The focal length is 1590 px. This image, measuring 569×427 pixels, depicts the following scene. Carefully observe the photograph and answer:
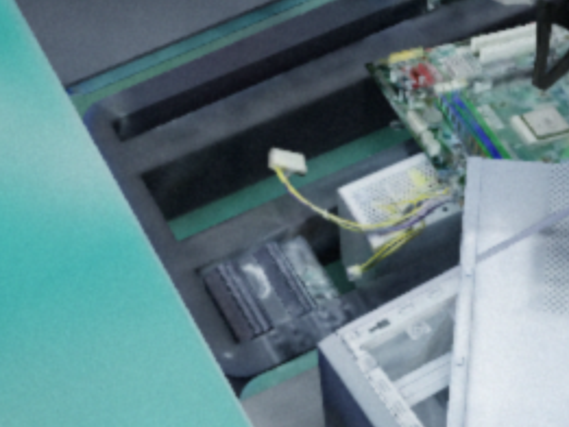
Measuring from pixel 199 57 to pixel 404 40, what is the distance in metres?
0.232

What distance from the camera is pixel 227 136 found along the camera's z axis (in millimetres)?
1727

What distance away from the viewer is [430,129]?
165.9 centimetres

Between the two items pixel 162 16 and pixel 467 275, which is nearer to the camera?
pixel 467 275

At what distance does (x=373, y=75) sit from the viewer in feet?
5.649

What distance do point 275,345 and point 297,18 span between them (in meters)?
0.434

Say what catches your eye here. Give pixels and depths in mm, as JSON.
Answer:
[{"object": "black computer component", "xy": [264, 275], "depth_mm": 1620}]

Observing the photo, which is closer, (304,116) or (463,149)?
(463,149)

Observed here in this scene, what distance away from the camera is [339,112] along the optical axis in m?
1.785

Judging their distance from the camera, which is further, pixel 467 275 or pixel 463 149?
pixel 463 149

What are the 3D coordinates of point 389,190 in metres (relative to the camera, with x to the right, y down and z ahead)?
(0.107, -0.023, 1.625)

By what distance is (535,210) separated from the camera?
143.7 cm

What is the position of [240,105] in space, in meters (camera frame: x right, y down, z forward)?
(-0.048, -0.119, 1.751)

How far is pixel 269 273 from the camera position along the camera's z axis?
161.9cm

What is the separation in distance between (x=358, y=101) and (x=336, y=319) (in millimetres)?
310

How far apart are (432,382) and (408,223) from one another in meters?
0.256

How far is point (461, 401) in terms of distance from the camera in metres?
1.328

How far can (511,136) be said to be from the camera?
165.4 centimetres
